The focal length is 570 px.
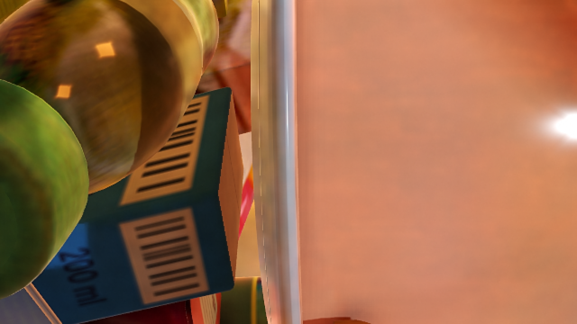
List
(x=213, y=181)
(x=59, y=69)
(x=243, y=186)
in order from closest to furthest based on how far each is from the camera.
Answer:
(x=59, y=69), (x=213, y=181), (x=243, y=186)

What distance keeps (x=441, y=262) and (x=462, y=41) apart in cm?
3.4

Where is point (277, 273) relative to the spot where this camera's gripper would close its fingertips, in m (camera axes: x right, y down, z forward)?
(-0.004, -0.013, -0.007)

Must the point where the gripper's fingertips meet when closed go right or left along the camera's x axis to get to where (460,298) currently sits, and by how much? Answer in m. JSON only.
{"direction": "right", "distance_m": 0.025}

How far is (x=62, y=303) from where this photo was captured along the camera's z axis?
0.522 feet

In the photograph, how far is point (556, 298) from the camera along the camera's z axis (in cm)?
9.3

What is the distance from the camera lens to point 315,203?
0.284ft

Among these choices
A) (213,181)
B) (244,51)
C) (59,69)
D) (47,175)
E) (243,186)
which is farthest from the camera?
(243,186)

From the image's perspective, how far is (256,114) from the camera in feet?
0.322

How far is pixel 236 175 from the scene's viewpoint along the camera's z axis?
186 mm

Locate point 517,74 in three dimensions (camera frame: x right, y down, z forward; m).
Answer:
(0.035, -0.013, 0.086)

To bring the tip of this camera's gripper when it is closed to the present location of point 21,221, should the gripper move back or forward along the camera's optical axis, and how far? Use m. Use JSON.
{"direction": "back", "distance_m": 0.019}

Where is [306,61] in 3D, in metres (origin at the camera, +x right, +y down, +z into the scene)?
(0.003, -0.015, 0.086)

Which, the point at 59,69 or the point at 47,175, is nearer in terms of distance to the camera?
the point at 47,175

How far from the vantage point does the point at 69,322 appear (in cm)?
16.4

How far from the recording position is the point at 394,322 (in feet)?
0.306

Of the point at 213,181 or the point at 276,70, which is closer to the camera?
the point at 276,70

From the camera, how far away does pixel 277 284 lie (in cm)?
8.9

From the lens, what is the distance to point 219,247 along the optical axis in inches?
5.95

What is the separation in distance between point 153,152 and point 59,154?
5.0 cm

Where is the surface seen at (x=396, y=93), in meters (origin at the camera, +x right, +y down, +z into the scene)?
(0.016, -0.010, 0.086)

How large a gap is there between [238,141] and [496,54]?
12.4 centimetres

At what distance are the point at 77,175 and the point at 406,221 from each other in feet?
0.165

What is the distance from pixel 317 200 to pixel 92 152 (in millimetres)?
44

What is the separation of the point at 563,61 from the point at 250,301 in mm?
165

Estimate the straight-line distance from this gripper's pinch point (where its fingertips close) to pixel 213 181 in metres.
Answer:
0.060
